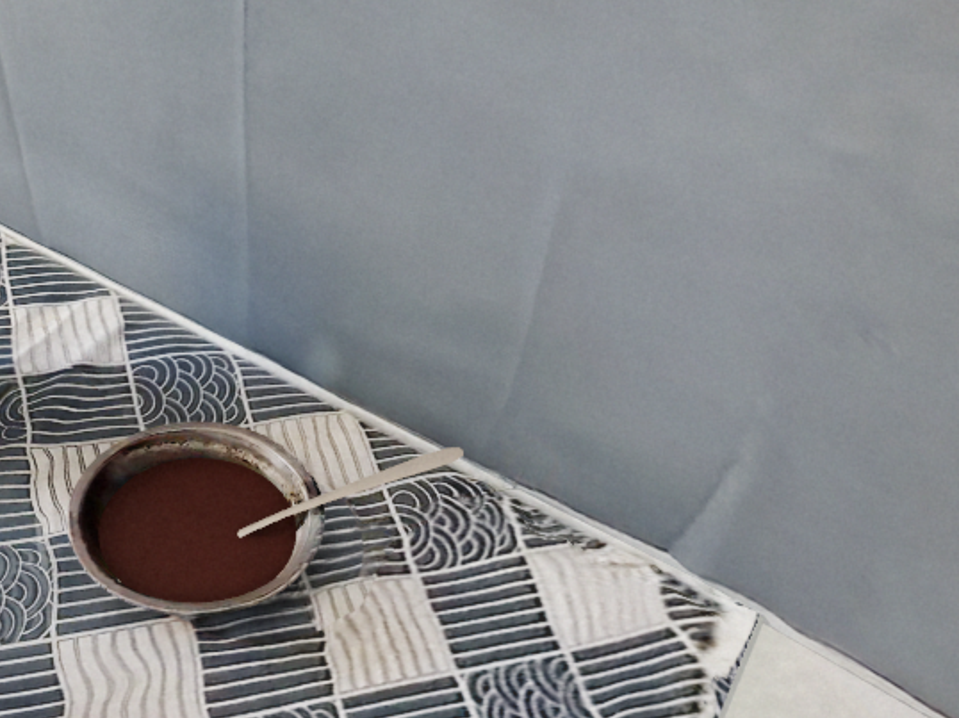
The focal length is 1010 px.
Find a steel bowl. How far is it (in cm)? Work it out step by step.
Pixel: (177, 524)
Edge pixels: (66, 519), (323, 519)
Apparent span = 323 - 66 = 257 px
Physical span ≈ 15.4 cm
Depth = focal length × physical span / apparent span = 1010 × 15.4 / 257 = 60.5 cm
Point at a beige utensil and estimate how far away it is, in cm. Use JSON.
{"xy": [377, 480], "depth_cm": 64.5}
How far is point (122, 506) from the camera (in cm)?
64.1
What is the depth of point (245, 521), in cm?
65.1
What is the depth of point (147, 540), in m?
0.627
